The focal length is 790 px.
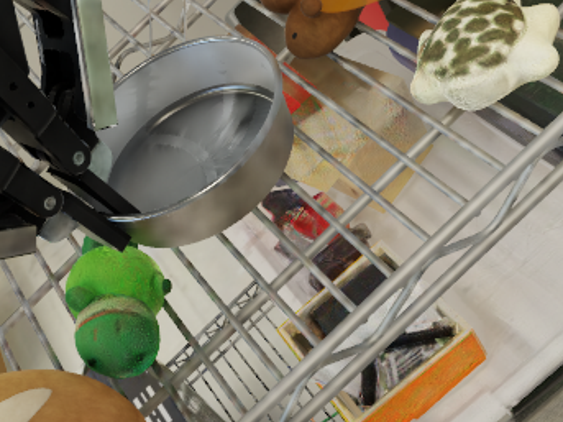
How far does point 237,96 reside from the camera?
35.3 centimetres

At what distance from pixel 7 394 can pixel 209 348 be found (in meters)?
0.086

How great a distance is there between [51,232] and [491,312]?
21.43 inches

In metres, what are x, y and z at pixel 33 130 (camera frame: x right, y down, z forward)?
(-0.080, -0.026, 0.251)

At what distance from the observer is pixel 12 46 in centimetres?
24.4

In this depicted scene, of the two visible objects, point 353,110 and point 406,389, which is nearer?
point 406,389

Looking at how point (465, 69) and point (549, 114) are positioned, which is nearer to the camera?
point (465, 69)

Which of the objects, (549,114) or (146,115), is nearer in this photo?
(146,115)

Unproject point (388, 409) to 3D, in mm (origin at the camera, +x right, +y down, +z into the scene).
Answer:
(90, 169, 679)

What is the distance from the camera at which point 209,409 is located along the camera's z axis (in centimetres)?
98.3

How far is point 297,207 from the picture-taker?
866mm

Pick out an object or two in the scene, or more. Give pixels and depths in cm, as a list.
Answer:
- silver pot (217, 110): 35.2 cm
- turtle plush (506, 55): 31.0 cm
- green plush toy (133, 299): 33.9 cm

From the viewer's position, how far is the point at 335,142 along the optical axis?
742 mm

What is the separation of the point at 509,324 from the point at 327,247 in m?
0.206

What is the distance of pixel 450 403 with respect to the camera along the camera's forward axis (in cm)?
71.4

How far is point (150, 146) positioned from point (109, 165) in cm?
6.8

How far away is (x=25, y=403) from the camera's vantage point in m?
0.302

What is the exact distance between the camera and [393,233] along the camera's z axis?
2.728 feet
